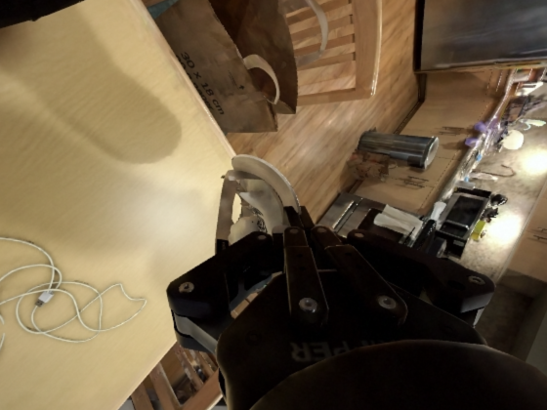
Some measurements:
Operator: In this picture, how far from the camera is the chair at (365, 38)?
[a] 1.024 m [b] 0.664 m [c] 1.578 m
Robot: b
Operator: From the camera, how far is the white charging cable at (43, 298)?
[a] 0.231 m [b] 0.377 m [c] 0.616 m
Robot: b
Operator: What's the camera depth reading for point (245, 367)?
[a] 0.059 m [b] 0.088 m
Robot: a
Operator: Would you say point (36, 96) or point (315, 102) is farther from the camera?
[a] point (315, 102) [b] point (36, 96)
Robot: a
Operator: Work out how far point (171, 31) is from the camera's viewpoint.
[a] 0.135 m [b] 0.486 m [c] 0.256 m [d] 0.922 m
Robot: b
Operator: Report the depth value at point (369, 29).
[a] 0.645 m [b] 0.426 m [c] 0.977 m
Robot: a
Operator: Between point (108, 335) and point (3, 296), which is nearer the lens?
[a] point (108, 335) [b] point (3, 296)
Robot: b
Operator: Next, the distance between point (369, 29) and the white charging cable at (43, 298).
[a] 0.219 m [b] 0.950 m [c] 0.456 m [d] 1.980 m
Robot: b
